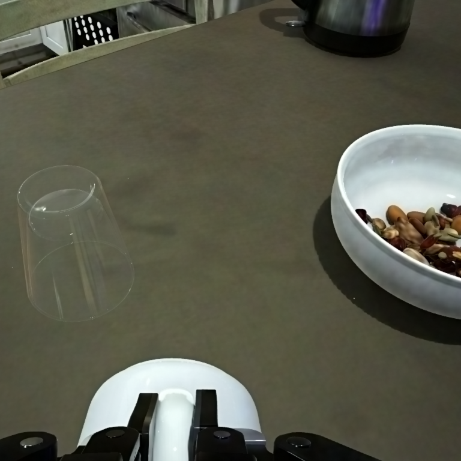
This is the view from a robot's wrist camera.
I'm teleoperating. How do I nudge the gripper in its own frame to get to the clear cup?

Left by 6.2 centimeters, then up by 6.8 centimeters, then forward by 10.7 centimeters.

